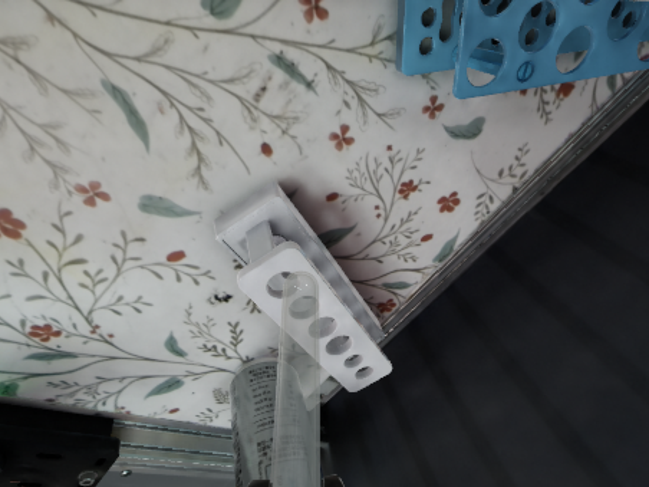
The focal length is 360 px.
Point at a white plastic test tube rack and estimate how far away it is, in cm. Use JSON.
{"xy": [260, 242], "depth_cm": 18.9}
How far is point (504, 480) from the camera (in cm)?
26.7
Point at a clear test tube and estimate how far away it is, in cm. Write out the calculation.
Position in the image: (296, 436)
Edges: (276, 394), (319, 394)
Apparent size = 319 - 276 = 43 px
True size ~ 1.2 cm
Distance from the camera = focal length * true size / apparent size = 360 * 1.2 / 43 = 10.0 cm
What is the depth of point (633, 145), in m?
0.295
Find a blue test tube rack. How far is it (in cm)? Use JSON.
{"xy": [595, 32], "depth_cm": 14.4}
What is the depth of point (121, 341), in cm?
24.7
